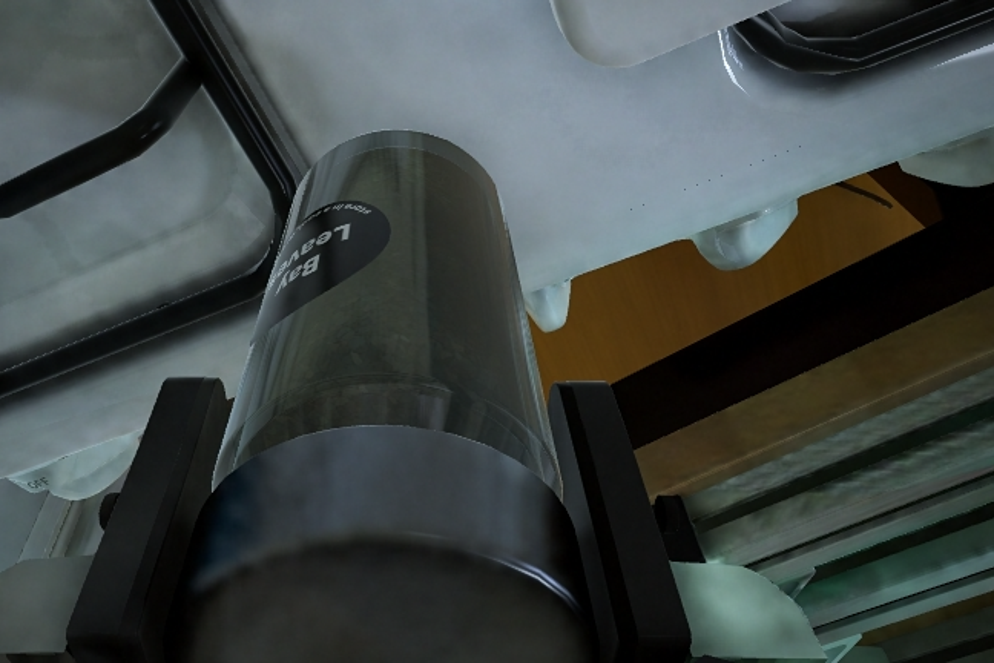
<question>How far away along the pointing direction is the grating at <169, 102> from the gripper fingertips? Give it in cm. Reply in plain English.</question>
<answer>Counting only the direction the gripper points, the grating at <169, 102> is ahead of the jaw tips by 7.4 centimeters.</answer>
<question>Where's the grating at <169, 102> relative to the claw, left or right? Reply in plain English.</question>
<answer>The lateral correction needed for the grating at <169, 102> is to the left.</answer>
